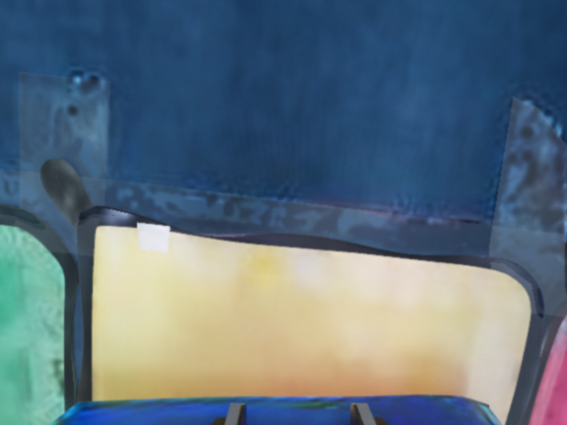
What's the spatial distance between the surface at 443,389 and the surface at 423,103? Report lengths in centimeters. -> Around 17.8 centimeters.
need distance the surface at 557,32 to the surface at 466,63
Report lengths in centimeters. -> Around 4.9 centimeters.
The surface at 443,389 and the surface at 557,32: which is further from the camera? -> The surface at 443,389.
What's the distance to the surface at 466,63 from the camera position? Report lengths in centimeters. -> Around 16.7 centimeters.
